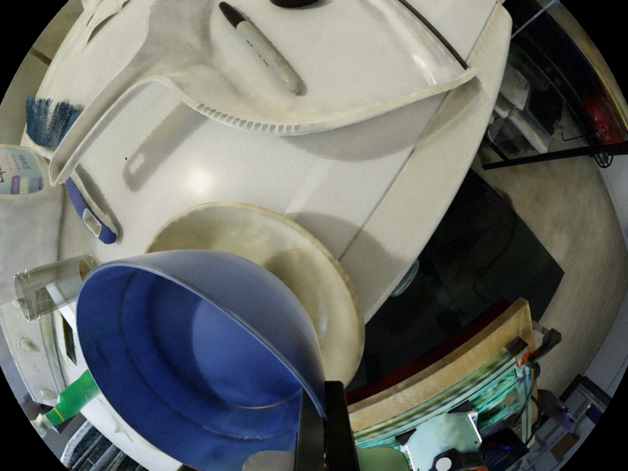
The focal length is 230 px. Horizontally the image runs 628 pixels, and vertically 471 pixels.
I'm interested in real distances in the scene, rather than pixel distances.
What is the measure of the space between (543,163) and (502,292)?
0.965m

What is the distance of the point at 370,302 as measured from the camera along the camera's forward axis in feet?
0.522

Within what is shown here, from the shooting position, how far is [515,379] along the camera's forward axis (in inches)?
11.96

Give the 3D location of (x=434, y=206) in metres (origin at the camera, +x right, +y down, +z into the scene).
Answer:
(0.084, -0.020, 0.147)

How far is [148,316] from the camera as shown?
10.1 cm

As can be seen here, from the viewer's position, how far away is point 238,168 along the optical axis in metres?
0.155

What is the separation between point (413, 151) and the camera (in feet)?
0.471

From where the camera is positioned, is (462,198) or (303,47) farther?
(462,198)

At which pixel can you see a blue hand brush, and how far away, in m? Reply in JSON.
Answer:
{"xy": [76, 117], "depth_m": 0.144}

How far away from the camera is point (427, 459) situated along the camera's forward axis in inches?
10.08

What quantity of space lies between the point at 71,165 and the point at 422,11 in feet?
1.035

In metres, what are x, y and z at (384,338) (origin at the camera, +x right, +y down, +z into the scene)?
(0.418, 0.611, 1.249)

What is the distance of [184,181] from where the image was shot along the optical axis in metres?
0.159

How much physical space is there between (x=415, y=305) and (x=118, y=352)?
1.361m

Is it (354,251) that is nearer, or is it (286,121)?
(286,121)

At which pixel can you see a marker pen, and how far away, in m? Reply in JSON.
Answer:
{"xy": [280, 73], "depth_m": 0.130}

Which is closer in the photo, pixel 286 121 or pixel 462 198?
pixel 286 121

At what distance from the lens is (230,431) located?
0.089 metres

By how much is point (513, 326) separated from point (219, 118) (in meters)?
0.565

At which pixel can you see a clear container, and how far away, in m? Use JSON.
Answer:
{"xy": [61, 285], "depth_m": 0.122}

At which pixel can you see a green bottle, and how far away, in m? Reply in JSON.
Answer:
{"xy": [93, 382], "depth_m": 0.292}
